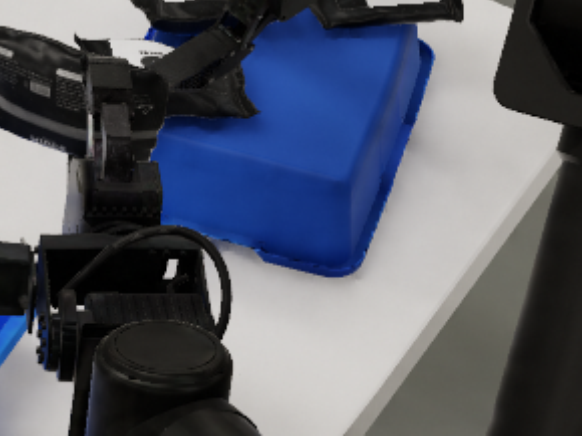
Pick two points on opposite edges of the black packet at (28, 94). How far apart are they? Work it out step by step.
Physical size ≈ 7.2 cm
Opposite edges: (16, 136), (47, 36)
Apparent size = √((47 − 16)² + (136 − 36)²) = 105 px
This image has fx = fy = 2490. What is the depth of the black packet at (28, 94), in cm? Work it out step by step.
Depth = focal length × physical size ÷ apparent size = 2490 × 7.2 ÷ 105 = 170.7 cm
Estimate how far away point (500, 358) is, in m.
2.990
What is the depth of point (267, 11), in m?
1.789
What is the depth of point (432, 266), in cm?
196.0
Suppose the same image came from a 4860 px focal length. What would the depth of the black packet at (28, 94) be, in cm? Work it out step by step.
Depth = focal length × physical size ÷ apparent size = 4860 × 7.2 ÷ 105 = 333.3 cm
